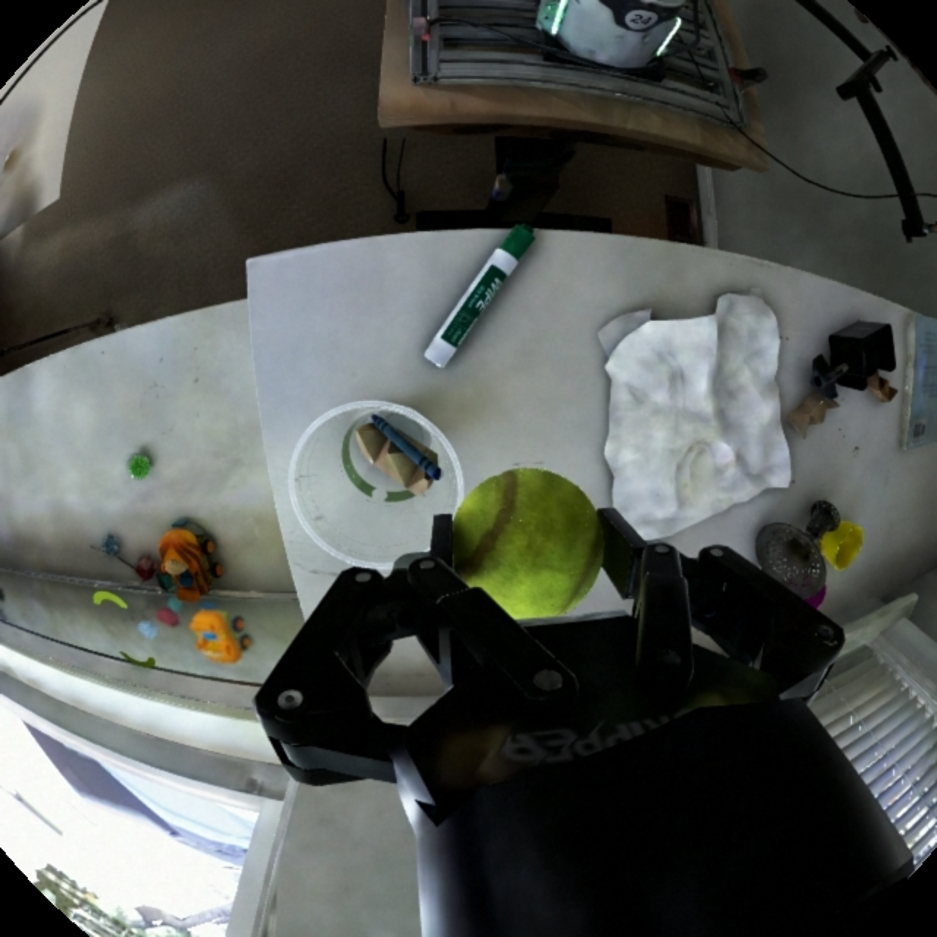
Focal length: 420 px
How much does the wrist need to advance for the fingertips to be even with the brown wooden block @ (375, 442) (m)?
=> Looks like 0.14 metres.
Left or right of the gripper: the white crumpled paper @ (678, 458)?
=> It's right for the white crumpled paper @ (678, 458).
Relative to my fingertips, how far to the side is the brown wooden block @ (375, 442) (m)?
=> 0.08 metres to the left.
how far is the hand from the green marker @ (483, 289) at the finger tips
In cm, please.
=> About 18 centimetres from the green marker @ (483, 289).
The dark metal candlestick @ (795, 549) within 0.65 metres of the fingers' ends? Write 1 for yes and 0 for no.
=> 1
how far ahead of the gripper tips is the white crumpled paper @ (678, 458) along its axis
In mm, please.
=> Around 149 millimetres to go.
